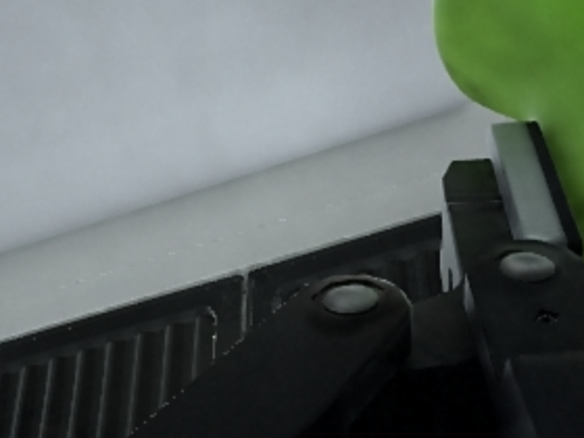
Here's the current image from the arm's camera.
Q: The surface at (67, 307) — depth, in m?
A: 0.451 meters
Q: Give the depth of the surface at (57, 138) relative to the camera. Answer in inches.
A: 17.6 inches
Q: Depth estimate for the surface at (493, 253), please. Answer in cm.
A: 12.5 centimeters
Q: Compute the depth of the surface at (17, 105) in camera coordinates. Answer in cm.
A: 43.5 centimeters
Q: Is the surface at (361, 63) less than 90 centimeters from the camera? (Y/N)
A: Y
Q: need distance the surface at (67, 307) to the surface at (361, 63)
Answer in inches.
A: 5.4 inches
